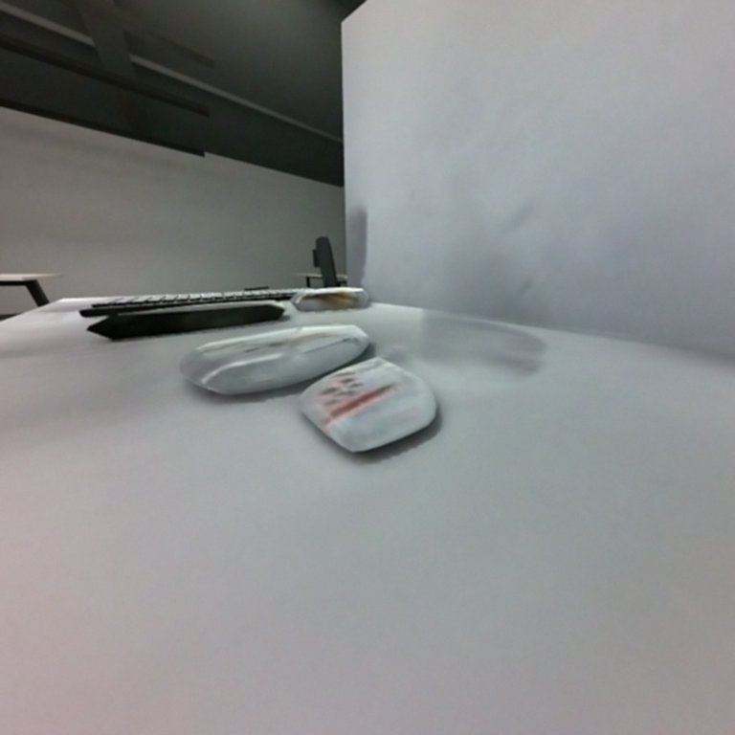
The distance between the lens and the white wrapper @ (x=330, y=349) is 17.9 cm.
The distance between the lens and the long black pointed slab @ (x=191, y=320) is 28.1 cm.
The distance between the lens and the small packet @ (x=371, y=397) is 12.4 cm.
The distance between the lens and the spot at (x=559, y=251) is 33.7 cm.
